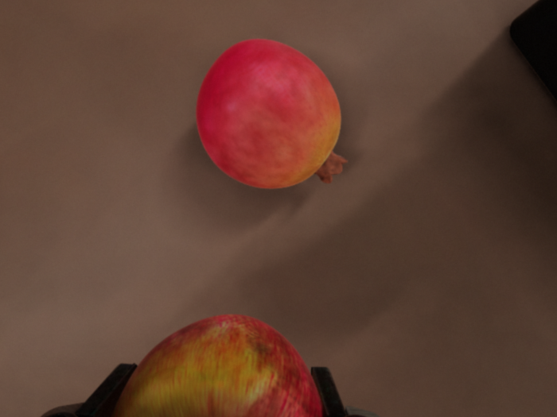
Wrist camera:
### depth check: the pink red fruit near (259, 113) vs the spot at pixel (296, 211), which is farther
The spot at pixel (296, 211)

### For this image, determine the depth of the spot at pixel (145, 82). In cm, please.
Approximately 22.2 centimeters

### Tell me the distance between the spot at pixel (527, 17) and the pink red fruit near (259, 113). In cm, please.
Approximately 18.9 centimeters

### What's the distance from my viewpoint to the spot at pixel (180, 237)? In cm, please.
Approximately 22.5 centimeters

